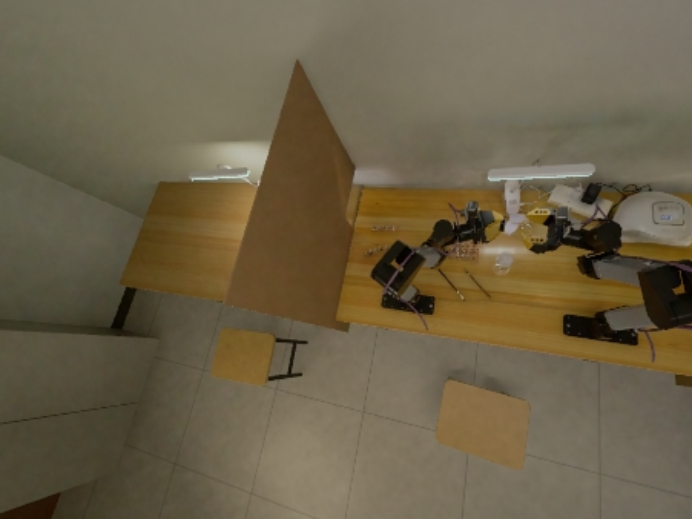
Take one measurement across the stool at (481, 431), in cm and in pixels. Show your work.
Physical size ≈ 25.9 cm
Edge pixels: (474, 455), (493, 391)
Size in pixels = sqrt((493 - 474)^2 + (455 - 391)^2) = 67 px
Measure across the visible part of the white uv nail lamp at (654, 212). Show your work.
Physical size ≈ 16.3 cm
Edge pixels: (652, 242), (656, 192)
Size in pixels = sqrt((656 - 652)^2 + (242 - 192)^2) = 50 px
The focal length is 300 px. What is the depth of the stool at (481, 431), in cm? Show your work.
Distance from the camera = focal length * physical size / size in pixels = 300 * 25.9 / 67 = 116.0 cm
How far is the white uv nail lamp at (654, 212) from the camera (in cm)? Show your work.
Distance from the camera = focal length * physical size / size in pixels = 300 * 16.3 / 50 = 97.8 cm
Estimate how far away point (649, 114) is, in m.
0.77
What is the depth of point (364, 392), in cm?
179.9
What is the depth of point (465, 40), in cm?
66.3
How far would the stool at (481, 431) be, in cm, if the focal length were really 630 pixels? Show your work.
Distance from the camera = focal length * physical size / size in pixels = 630 * 25.9 / 67 = 243.5 cm
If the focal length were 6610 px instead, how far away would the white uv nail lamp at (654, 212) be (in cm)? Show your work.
Distance from the camera = focal length * physical size / size in pixels = 6610 * 16.3 / 50 = 2154.9 cm
